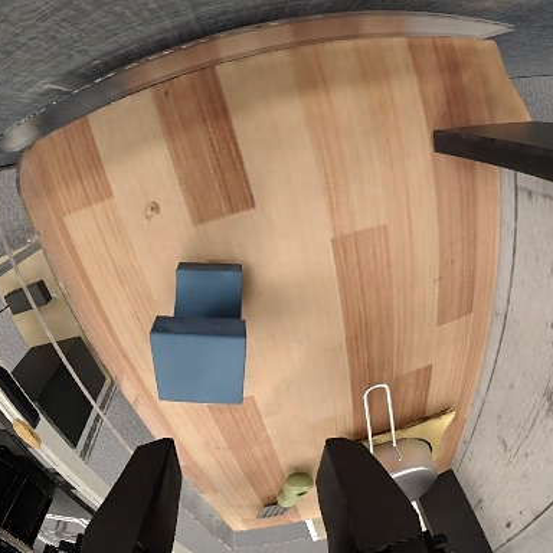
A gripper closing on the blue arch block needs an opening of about 2.9 cm.
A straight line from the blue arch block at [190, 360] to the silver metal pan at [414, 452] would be 20.3 cm long.
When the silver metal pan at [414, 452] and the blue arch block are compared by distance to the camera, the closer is the blue arch block.
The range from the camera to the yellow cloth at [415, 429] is 19.7 cm.
